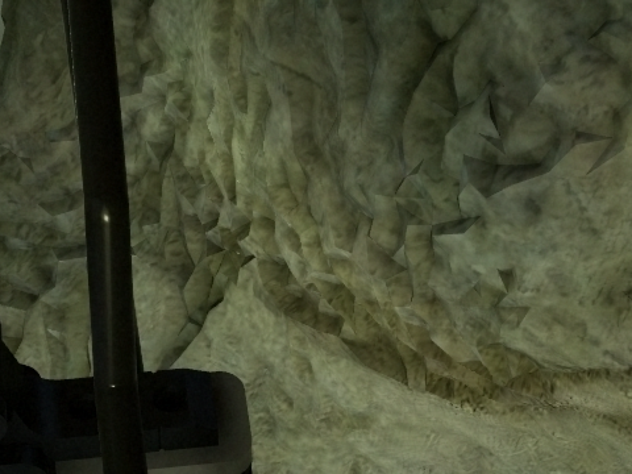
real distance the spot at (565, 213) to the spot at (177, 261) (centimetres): 26.1
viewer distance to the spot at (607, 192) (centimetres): 94.7
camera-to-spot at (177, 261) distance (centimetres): 115.1
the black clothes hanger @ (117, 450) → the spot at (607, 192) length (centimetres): 58.9
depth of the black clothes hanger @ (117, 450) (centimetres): 37.8
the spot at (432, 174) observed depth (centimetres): 98.4
